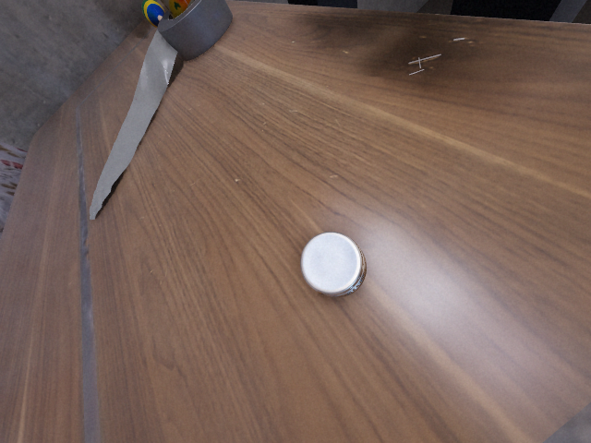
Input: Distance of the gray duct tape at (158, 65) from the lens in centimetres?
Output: ~35.8 cm
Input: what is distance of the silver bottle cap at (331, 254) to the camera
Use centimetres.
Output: ~11.5 cm
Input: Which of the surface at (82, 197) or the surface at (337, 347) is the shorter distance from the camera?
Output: the surface at (337, 347)
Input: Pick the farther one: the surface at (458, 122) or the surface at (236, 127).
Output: the surface at (236, 127)
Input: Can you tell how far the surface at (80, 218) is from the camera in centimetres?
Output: ~31.1 cm
